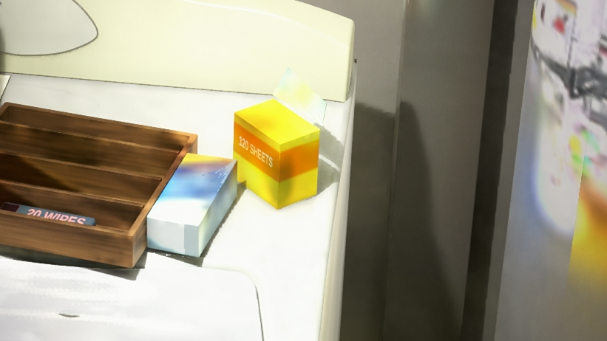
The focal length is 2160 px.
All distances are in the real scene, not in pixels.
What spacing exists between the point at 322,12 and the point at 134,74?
0.30 meters

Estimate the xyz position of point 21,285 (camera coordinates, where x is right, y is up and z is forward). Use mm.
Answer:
(-376, -153, 2884)

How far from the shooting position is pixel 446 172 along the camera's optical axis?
3.77m

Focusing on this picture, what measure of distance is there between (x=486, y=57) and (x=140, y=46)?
672 mm

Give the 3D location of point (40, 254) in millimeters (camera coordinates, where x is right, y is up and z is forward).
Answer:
(-355, -113, 2918)

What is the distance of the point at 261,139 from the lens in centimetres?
296.8

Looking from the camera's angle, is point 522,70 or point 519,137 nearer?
point 519,137

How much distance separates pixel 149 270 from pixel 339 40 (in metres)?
0.56

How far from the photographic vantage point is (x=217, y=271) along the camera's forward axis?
2.89 m

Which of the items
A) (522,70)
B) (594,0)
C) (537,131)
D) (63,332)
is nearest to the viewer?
(63,332)

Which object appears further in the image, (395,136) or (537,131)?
(395,136)

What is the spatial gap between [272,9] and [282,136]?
1.199 ft

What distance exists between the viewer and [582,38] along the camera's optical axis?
10.164 ft

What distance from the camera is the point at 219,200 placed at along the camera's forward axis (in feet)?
9.63

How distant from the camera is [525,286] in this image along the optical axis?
340.1cm

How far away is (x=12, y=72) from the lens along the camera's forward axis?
3.28 metres

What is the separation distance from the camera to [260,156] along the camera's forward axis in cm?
298.4
